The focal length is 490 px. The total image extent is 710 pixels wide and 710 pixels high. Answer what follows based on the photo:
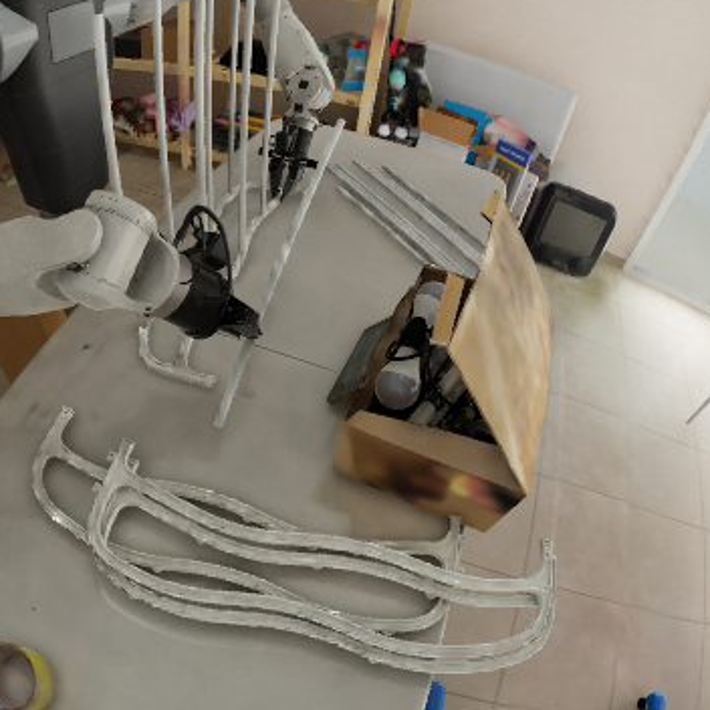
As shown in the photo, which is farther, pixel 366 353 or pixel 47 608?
pixel 366 353

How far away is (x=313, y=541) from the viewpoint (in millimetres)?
539

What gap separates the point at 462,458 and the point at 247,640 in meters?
0.33

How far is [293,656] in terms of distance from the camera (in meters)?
0.49

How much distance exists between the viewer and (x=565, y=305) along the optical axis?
2.12 metres

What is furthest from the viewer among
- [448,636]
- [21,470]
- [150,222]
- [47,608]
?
[448,636]

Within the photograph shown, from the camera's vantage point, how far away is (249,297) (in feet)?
2.77

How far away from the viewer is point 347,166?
47.59 inches

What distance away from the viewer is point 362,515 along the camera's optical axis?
0.62m

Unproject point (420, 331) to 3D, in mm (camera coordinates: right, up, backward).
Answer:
(87, 31, -645)

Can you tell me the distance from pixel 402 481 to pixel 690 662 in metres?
1.43

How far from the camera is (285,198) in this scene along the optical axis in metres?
1.07

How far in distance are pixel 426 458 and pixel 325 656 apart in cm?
26.4

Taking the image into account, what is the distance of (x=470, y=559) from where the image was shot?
1.30 meters

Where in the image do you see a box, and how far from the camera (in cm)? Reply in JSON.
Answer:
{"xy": [402, 462], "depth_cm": 57.3}

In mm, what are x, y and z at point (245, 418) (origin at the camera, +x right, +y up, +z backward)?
(-158, -91, -688)

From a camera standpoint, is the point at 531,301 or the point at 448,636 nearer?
the point at 531,301

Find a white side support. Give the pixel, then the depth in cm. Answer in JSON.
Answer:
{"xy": [426, 571], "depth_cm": 53.0}

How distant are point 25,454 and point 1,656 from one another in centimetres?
29.0
